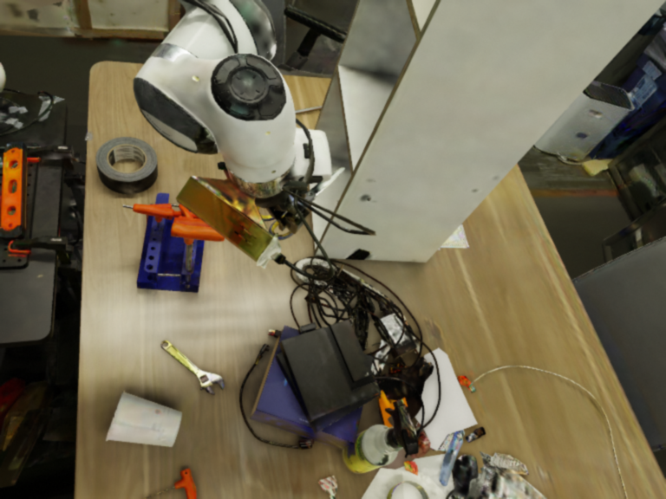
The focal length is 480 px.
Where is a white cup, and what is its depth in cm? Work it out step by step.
Pixel: (130, 420)
Opposite edges: (113, 415), (175, 437)
Span in pixels = √((175 − 113)² + (437 − 415)²) = 66 px
Physical span ≈ 11.0 cm
Distance = focal length × physical span / span in pixels = 480 × 11.0 / 66 = 80.0 cm
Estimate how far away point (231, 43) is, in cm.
50.4
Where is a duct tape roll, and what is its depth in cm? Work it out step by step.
Pixel: (112, 178)
Opposite edges: (126, 136), (126, 193)
Span in pixels = 193 − 136 = 57 px
Physical span ≈ 13.6 cm
Distance = focal length × physical span / span in pixels = 480 × 13.6 / 57 = 114.5 cm
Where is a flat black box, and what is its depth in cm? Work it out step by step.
Pixel: (342, 366)
Opposite edges: (313, 330), (345, 408)
Span in pixels = √((345 − 313)² + (408 − 330)²) = 84 px
Physical span ≈ 15.4 cm
Distance = focal length × physical span / span in pixels = 480 × 15.4 / 84 = 88.0 cm
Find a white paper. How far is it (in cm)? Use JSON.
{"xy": [451, 408], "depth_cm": 105.0}
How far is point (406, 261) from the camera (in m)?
1.217
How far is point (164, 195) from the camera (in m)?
1.032
